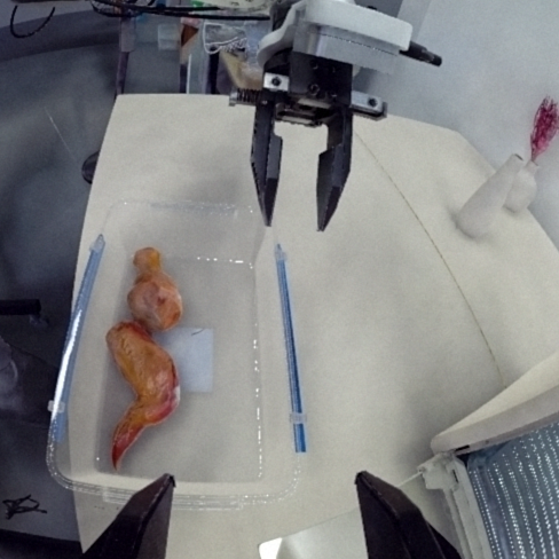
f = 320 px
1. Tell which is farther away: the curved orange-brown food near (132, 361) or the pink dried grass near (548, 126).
the pink dried grass
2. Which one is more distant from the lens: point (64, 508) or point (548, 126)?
point (64, 508)
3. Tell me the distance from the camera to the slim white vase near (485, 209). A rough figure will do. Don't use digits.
fourteen inches
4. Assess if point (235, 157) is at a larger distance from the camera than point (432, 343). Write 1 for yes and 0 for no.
1
